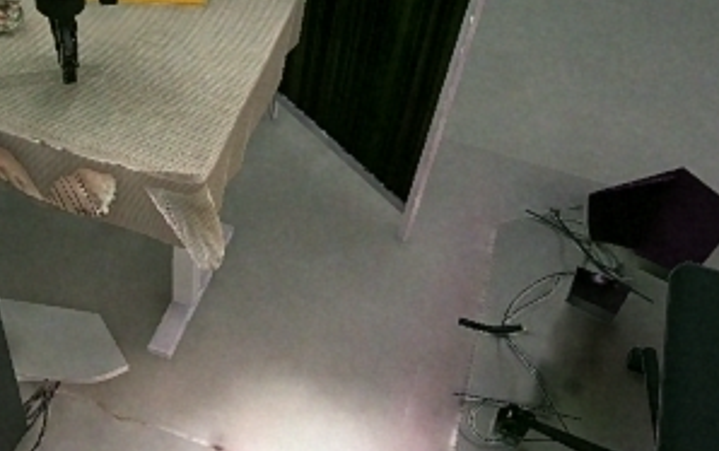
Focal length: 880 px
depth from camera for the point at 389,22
6.5 feet.
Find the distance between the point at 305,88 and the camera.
7.6 feet.
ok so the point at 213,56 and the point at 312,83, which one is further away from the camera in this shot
The point at 312,83.
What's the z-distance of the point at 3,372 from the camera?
5.0 feet.
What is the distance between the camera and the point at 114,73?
4.6 feet.
